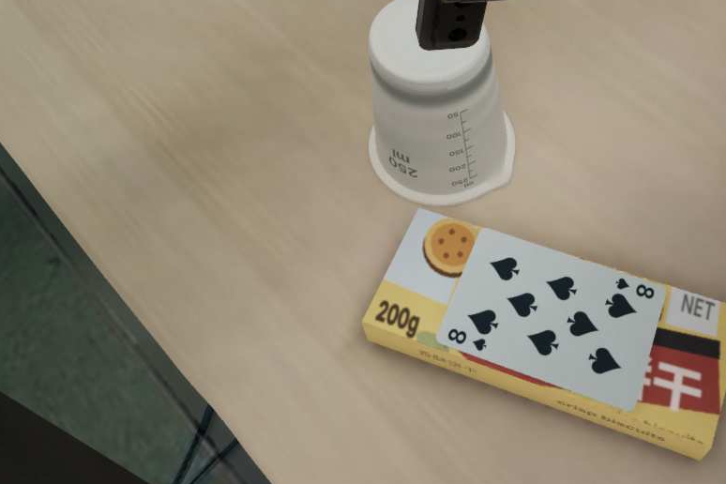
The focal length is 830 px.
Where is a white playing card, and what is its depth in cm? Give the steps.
Position in the image: (588, 353)
Edges: (458, 281), (650, 350)
Size in pixels = √((650 - 458)² + (350 - 281)²) = 204 px
Physical size ≈ 8.6 cm
Distance from the camera = focal length × physical size / size in pixels = 830 × 8.6 / 204 = 35.0 cm
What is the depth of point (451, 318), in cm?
35.2
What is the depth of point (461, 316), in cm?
35.3
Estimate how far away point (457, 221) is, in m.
0.381
